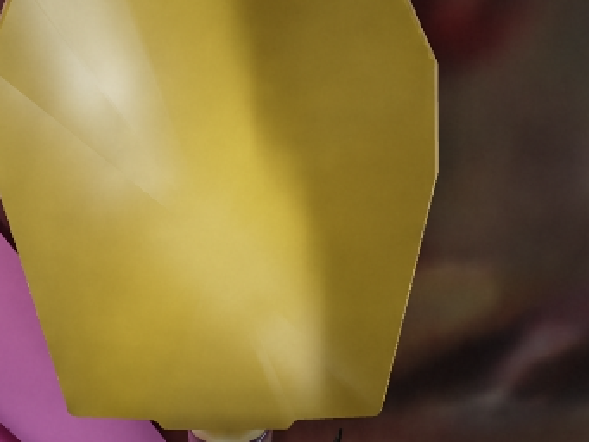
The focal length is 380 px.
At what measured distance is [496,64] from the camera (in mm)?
70

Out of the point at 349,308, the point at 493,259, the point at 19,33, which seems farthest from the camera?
the point at 493,259

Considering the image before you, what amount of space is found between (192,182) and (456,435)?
12.0 cm

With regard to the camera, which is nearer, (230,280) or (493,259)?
(230,280)

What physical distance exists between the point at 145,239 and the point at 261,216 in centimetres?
1.5

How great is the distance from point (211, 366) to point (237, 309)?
13mm

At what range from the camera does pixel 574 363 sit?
10.8cm

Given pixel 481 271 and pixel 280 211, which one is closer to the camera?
pixel 280 211

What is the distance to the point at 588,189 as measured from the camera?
0.083m

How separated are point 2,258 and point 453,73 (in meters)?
0.094

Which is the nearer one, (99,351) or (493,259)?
(99,351)

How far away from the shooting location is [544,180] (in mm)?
81

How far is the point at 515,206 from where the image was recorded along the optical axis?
8.3 centimetres

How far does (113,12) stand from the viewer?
36mm

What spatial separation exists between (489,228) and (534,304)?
0.088 feet

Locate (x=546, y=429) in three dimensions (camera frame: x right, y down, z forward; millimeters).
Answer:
(75, 64, 121)

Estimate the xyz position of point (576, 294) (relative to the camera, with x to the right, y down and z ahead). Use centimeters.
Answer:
(6.5, 1.8, 9.7)

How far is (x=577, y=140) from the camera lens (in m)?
0.078

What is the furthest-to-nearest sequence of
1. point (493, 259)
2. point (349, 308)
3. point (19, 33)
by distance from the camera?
point (493, 259)
point (349, 308)
point (19, 33)

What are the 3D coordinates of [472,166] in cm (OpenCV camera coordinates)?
(3.3, -1.0, 7.8)

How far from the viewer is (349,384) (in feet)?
0.211

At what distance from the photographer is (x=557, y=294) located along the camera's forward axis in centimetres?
9.6
